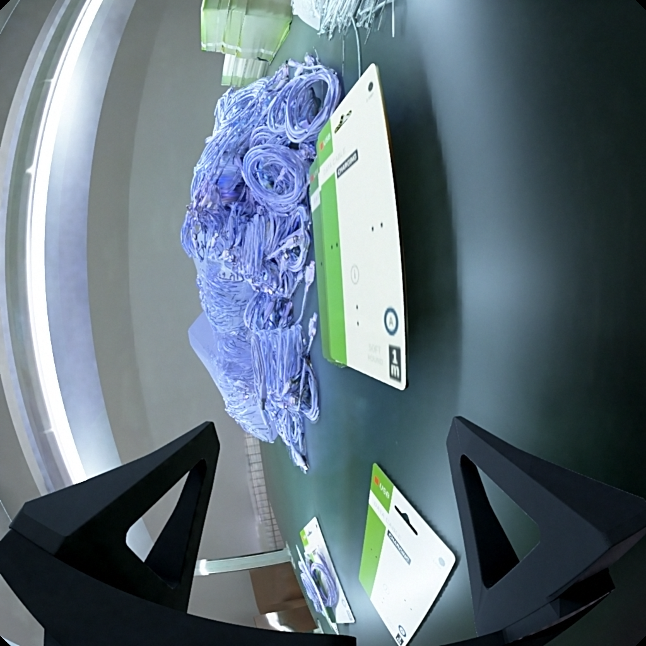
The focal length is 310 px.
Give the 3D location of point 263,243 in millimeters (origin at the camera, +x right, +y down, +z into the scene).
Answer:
(-76, -101, 383)

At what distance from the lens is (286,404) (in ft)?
1.156

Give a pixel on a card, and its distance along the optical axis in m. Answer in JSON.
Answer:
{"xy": [366, 171], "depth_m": 0.159}

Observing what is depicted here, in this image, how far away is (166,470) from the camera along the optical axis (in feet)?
0.233

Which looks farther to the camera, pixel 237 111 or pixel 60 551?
pixel 237 111

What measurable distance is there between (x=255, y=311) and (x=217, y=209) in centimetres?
16.5

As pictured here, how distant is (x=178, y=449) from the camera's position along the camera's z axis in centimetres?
7.9

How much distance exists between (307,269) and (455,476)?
0.269 metres

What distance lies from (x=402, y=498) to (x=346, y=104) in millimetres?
266

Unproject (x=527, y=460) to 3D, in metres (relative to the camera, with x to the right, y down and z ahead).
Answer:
(0.052, 0.035, 0.062)

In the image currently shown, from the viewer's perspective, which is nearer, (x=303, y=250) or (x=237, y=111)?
(x=303, y=250)

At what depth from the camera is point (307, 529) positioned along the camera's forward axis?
437mm

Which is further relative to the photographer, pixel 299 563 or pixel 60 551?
pixel 299 563

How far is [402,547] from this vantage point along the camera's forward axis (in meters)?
0.178

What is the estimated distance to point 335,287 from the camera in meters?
0.217

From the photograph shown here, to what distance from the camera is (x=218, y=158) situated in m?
0.343

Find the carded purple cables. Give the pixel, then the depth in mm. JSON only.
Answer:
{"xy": [334, 592], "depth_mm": 326}

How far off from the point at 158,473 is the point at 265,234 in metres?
0.367

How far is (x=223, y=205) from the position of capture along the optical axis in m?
0.421
